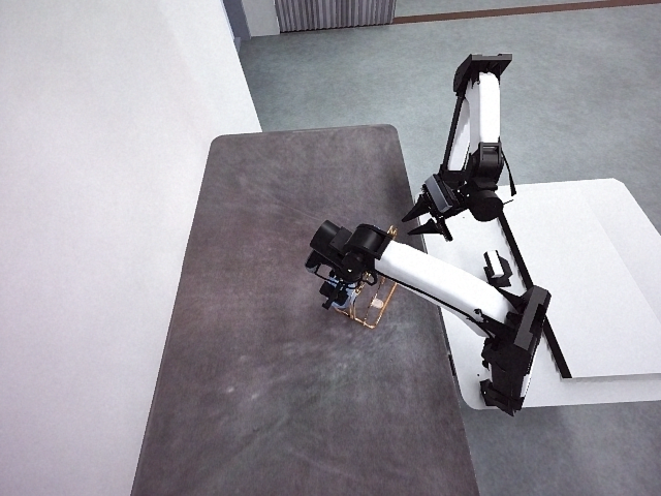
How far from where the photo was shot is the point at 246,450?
642mm

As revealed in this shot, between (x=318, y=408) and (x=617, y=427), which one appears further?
(x=617, y=427)

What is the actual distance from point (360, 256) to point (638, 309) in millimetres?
831

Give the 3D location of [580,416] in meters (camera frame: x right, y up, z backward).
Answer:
(1.154, -0.778, -1.258)

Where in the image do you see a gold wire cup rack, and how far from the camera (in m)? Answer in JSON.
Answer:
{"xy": [377, 305], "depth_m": 0.642}

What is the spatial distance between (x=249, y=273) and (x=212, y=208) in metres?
0.31

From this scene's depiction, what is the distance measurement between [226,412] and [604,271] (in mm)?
1090

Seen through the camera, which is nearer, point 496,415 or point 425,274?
point 425,274

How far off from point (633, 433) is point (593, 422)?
0.527 ft

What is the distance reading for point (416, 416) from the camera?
656 mm

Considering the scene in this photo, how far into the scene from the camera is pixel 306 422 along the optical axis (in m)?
0.66

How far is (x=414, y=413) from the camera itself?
659 millimetres

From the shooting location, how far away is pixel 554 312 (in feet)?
2.37

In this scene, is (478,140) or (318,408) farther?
(318,408)

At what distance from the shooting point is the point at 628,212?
88.9 centimetres

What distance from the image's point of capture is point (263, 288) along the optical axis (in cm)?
82.6

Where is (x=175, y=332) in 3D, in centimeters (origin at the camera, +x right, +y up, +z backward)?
(-44.3, -24.0, -77.9)

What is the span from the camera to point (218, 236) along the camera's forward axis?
3.023 ft
